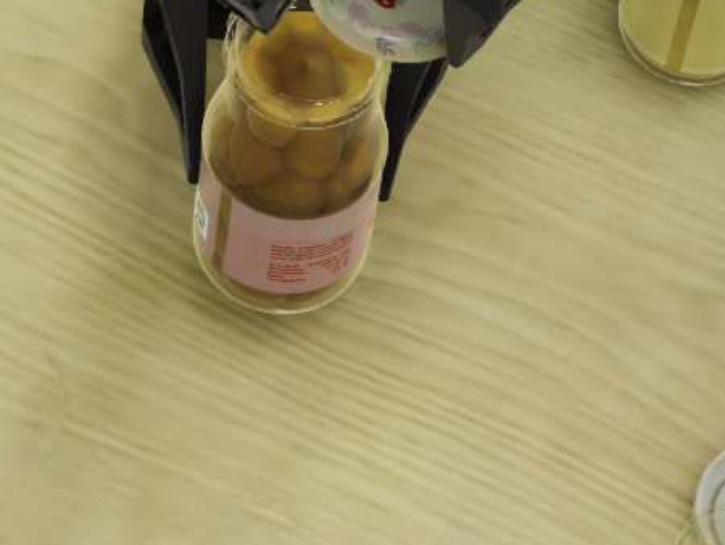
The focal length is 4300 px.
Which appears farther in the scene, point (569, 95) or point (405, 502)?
point (569, 95)

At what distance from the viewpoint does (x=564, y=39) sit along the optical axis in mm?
1602

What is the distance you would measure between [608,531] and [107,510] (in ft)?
0.570

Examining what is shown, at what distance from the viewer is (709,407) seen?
152.4cm

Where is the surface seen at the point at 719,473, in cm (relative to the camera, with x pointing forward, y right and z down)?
(150.7, 12.5, 7.0)

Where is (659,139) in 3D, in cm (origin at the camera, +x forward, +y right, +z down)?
(158.2, 10.9, -4.9)

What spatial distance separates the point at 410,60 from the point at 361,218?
0.104 metres

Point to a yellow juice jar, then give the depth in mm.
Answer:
(687, 16), 1558 mm

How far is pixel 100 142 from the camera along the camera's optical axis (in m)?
1.558

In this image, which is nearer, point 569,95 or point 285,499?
point 285,499

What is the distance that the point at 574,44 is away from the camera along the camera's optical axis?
1601 mm

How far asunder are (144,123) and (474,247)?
0.129 m

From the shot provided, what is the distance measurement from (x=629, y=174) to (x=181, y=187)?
0.164 meters

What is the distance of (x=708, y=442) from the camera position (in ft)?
4.974

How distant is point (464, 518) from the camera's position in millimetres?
1490

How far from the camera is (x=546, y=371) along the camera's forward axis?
1.525 metres

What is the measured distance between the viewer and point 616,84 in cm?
159.4
